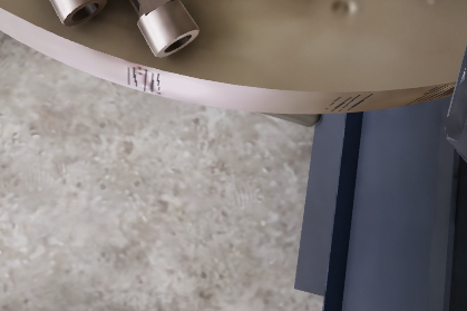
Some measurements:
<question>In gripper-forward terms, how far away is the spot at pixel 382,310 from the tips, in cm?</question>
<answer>Something like 23 centimetres.</answer>
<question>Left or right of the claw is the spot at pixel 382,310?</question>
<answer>The spot at pixel 382,310? right.</answer>
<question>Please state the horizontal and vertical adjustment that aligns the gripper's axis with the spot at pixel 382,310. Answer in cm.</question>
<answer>The gripper should go 16 centimetres right and 28 centimetres down.</answer>
